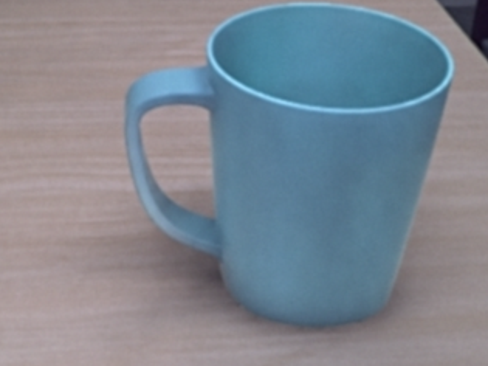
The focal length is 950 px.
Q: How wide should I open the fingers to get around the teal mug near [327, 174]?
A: 11.0 cm
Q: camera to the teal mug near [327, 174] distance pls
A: 32.1 cm
